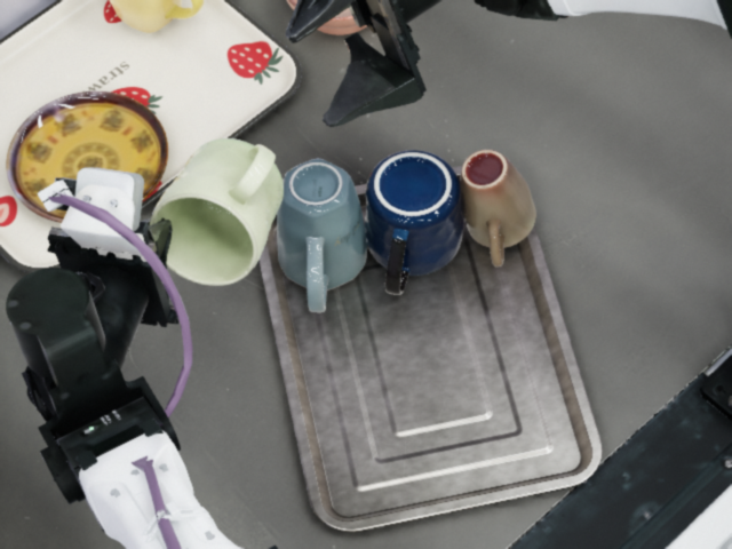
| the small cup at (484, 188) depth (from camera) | 1.60 m. |
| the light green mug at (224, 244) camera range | 1.45 m. |
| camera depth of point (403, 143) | 1.74 m. |
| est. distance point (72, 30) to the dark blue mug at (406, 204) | 0.44 m. |
